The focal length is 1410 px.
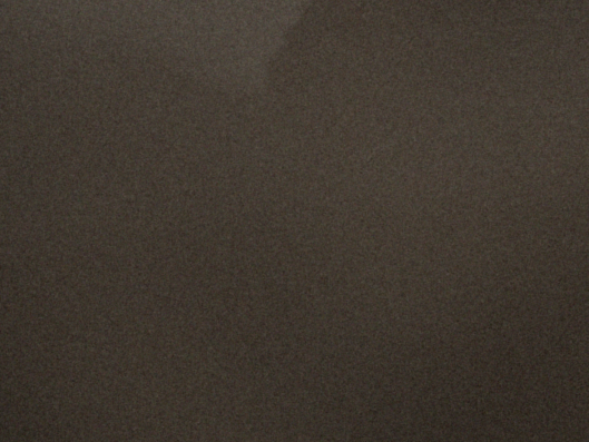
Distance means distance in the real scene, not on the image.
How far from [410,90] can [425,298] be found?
0.07 metres

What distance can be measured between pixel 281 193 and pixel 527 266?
83 mm

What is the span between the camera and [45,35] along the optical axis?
408 mm

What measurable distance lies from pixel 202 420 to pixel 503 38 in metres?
0.16

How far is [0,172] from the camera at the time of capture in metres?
0.43

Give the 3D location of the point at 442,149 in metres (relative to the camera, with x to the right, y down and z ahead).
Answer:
(0.045, -0.022, 0.433)

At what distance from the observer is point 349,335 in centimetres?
46.3

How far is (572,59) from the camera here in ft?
1.38

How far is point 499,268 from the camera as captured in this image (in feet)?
1.49

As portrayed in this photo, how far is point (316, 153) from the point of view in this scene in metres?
0.43

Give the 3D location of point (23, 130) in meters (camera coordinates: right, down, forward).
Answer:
(-0.081, -0.027, 0.422)

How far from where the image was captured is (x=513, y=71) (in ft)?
1.38

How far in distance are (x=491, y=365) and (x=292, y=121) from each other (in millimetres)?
112

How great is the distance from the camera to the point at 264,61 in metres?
0.42

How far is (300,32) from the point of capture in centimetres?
41.2

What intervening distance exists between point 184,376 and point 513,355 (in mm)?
109

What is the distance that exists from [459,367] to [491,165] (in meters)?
0.07

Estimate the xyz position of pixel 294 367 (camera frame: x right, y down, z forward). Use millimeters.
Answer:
(0, 48, 468)
